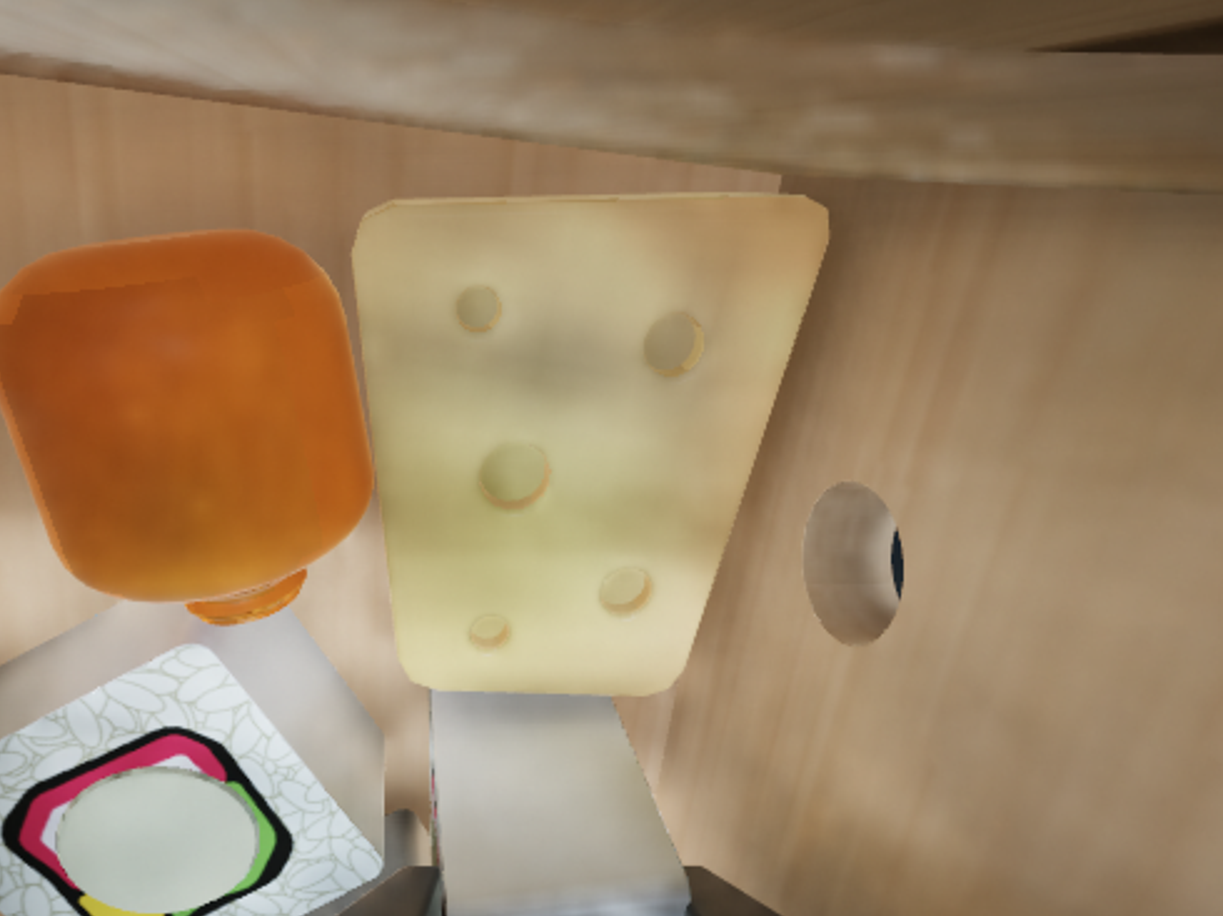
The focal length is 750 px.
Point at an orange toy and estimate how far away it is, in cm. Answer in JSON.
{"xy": [213, 445], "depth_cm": 5.8}
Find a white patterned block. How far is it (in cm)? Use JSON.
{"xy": [121, 807], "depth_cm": 7.7}
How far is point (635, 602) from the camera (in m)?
0.08
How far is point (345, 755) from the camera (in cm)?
9.0
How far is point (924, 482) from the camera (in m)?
0.06
